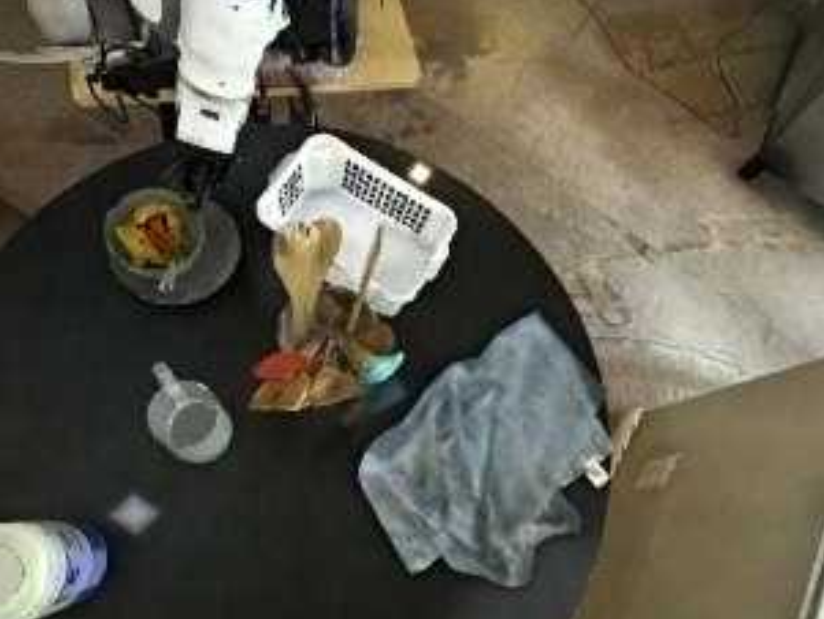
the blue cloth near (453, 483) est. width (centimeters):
31
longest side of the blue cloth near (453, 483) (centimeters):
45
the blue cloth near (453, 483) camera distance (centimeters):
87
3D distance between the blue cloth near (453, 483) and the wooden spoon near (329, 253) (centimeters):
41
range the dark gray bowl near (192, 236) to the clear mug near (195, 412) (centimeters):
27
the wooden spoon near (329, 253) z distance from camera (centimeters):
73
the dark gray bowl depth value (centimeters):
86
